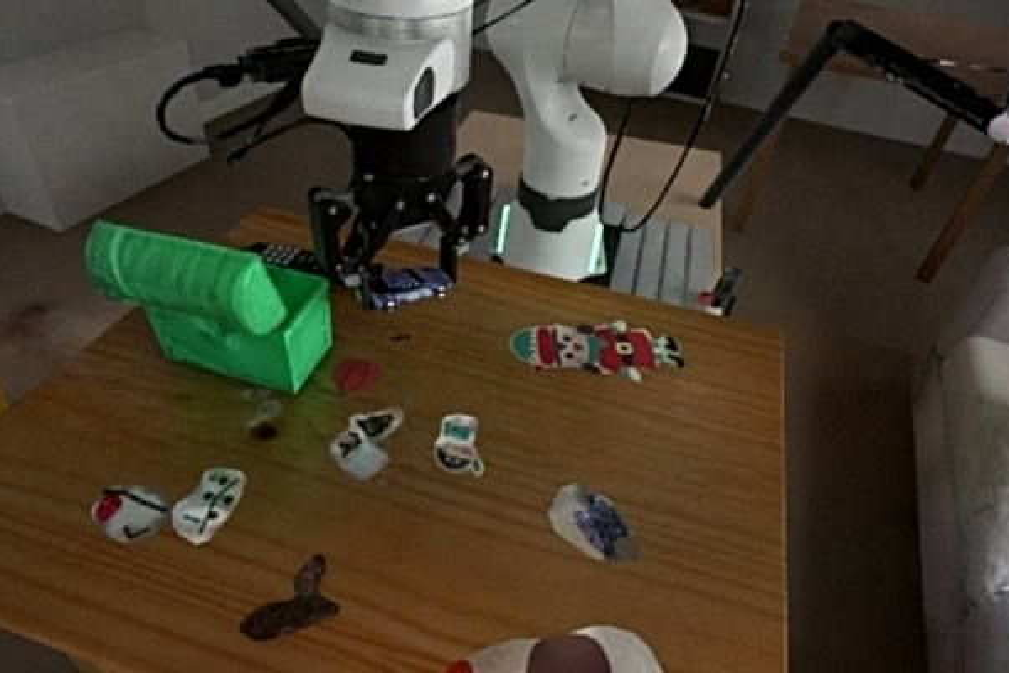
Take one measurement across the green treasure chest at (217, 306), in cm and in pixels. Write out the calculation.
True span ≈ 19.6 cm
Edges: (87, 270), (331, 339)
Apparent span = √((331 - 87)² + (339 - 270)²) = 254 px
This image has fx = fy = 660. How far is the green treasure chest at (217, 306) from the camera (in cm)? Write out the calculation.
Depth = focal length · true span / apparent span = 660 · 19.6 / 254 = 50.9 cm
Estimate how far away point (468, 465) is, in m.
0.519
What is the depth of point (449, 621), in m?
0.423
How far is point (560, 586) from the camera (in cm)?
44.6
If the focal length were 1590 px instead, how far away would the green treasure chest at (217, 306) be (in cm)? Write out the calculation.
Depth = focal length · true span / apparent span = 1590 · 19.6 / 254 = 122.7 cm
